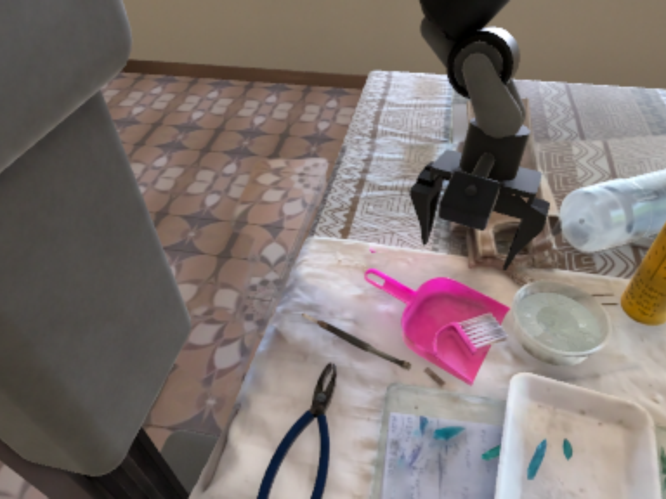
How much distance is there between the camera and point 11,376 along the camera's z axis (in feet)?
0.950

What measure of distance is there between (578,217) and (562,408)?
295 millimetres

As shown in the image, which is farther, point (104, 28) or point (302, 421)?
point (302, 421)

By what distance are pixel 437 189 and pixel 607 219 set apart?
29.8 centimetres

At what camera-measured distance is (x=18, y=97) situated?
0.727 ft

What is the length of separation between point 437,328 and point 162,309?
0.356m

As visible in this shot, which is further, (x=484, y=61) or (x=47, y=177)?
(x=484, y=61)

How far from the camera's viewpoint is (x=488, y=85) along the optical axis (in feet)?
1.354

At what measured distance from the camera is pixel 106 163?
0.332 m

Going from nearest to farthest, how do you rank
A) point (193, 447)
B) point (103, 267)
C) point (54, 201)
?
point (54, 201) < point (103, 267) < point (193, 447)

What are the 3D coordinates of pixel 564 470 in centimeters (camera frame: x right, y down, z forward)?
(24.0, 22.8, 49.5)

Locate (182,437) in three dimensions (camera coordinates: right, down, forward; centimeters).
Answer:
(-34.4, 43.3, 112.3)

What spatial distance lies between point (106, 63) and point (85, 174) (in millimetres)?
75

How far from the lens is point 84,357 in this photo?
33.7 centimetres

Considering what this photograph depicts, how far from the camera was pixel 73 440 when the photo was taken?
13.87 inches

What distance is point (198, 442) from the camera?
3.650ft

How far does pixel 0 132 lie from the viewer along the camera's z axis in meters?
0.216
